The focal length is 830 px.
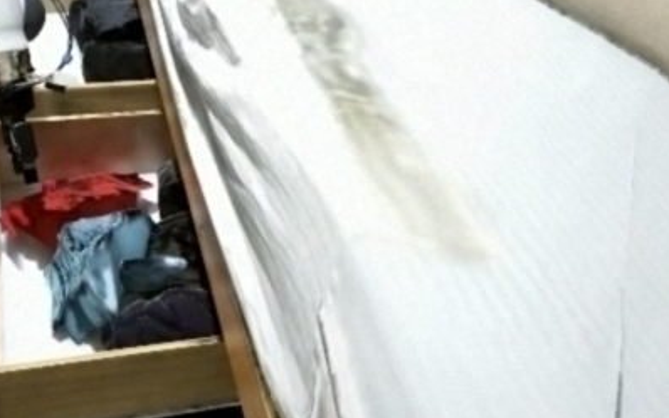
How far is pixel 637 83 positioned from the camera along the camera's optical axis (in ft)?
2.90

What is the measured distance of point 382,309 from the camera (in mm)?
627

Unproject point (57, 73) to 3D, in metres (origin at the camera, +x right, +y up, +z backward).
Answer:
(-0.447, 0.220, -1.319)

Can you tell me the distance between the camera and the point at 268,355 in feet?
2.60

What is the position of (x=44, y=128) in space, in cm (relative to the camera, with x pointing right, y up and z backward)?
(-54.6, 15.2, -153.0)

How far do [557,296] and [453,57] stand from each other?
0.34 m

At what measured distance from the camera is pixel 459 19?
37.22 inches

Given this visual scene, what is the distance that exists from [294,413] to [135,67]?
1.23 metres

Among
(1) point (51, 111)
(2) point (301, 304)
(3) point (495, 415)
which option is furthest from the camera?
(1) point (51, 111)

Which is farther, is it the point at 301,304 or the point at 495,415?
the point at 301,304

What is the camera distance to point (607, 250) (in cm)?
66.5

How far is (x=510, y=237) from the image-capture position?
66.8 centimetres

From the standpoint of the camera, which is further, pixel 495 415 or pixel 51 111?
pixel 51 111

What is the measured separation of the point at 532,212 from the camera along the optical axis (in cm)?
69.3

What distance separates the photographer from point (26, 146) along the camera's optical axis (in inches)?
51.19

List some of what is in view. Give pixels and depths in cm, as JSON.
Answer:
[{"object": "light blue cloth", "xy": [118, 245], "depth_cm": 133.1}]

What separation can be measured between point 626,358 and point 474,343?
0.339 feet

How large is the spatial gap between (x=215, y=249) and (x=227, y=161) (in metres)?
0.14
